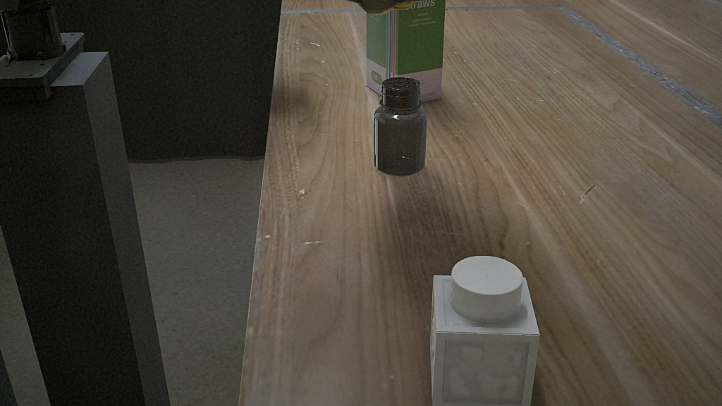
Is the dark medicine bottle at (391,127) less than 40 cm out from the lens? no
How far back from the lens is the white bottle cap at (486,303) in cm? I'd estimate 36.9 cm.
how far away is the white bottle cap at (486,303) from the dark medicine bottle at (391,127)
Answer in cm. That's roughly 27.9 cm.
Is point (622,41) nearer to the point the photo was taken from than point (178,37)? yes
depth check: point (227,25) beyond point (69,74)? yes
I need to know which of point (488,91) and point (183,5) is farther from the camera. Point (183,5), I'd say.
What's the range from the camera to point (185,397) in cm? It's roughly 164.1 cm from the lens.
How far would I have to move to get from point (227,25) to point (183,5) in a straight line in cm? Somewhere around 15.7 cm.
